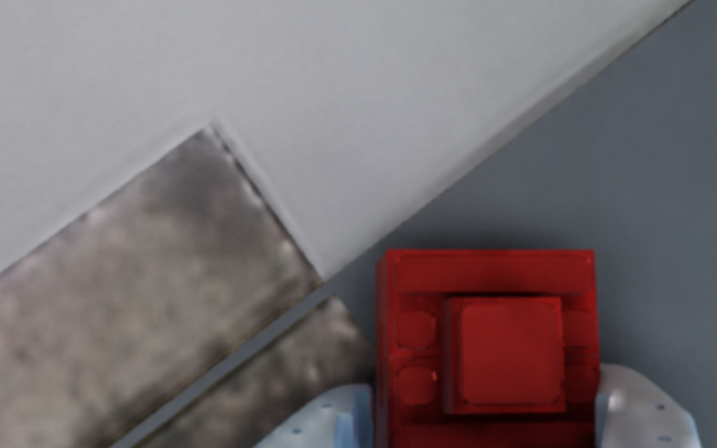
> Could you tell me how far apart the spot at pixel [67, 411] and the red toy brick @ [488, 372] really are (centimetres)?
roughly 7.0 cm
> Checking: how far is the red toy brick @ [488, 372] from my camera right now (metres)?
Depth: 0.161 m.
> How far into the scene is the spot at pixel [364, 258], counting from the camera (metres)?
Looks like 0.195 m.
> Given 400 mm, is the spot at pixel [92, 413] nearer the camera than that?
Yes.
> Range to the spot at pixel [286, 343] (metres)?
Maybe 0.192 m.
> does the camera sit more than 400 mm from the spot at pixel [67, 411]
No.
